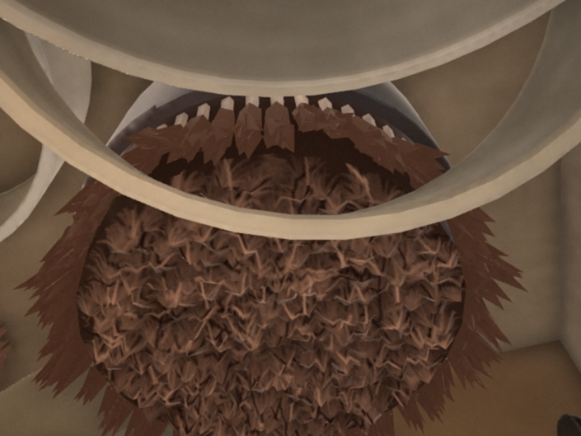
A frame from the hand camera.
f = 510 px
Looking through the camera, the ring at x=542, y=127 is about 6 cm away.
Along the optical axis, point x=508, y=365 lies beyond point x=337, y=250 by 9 cm.
Going straight from point x=198, y=173 to the ring at x=542, y=127 covers 5 cm.
Point x=164, y=304 has a depth from the camera of 9 cm.
